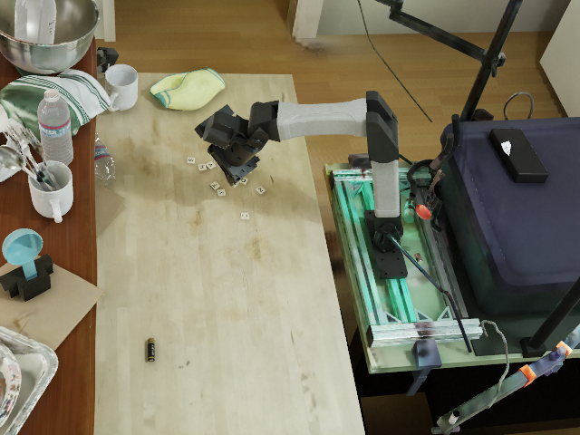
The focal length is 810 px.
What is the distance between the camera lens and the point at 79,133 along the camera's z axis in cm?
181.9

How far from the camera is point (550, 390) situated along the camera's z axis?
2578 mm

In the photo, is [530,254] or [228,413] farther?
[530,254]

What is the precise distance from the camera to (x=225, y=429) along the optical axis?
1.617 meters

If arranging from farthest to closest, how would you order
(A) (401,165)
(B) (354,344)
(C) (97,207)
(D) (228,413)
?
(B) (354,344), (A) (401,165), (C) (97,207), (D) (228,413)

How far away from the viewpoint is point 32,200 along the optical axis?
1646 mm

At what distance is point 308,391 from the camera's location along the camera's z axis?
1.694 m

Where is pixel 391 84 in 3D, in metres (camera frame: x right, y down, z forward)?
(0.456, -0.599, 3.668)

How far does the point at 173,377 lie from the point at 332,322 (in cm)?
37.1

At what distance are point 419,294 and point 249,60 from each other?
1.957m

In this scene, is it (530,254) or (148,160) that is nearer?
(530,254)

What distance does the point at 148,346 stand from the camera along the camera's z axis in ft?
5.542

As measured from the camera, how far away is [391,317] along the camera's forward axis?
1867 millimetres

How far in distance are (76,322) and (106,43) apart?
228.8 centimetres

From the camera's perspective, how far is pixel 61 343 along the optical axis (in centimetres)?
150.3

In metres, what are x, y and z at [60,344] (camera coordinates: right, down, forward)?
(-0.425, 0.236, 1.504)

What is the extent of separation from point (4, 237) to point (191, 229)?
437mm
